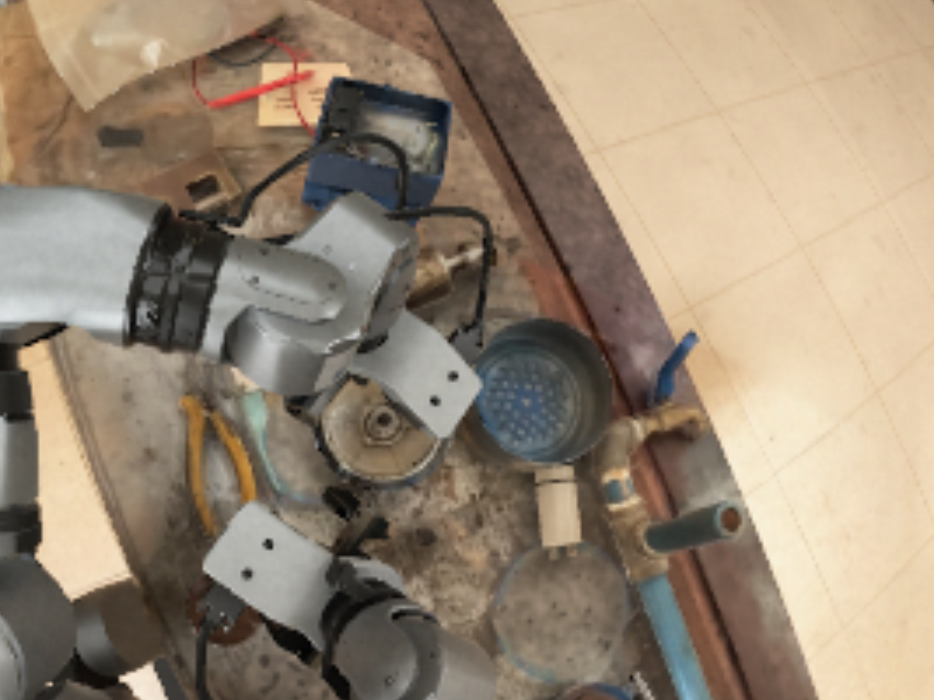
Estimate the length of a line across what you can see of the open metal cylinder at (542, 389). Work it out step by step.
Physical span: about 13.1 cm
Opposite edges: (526, 472), (556, 322)
Apparent span = sqrt((556 - 526)^2 + (472 - 322)^2) = 153 px
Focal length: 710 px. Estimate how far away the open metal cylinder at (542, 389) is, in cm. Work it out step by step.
Depth = focal length * physical span / apparent span = 710 * 13.1 / 153 = 60.8 cm
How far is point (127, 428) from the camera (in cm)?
52.8
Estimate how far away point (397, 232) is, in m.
0.337
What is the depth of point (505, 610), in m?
0.550
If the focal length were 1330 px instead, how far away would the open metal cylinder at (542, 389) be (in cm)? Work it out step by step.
Depth = focal length * physical span / apparent span = 1330 * 13.1 / 153 = 113.9 cm
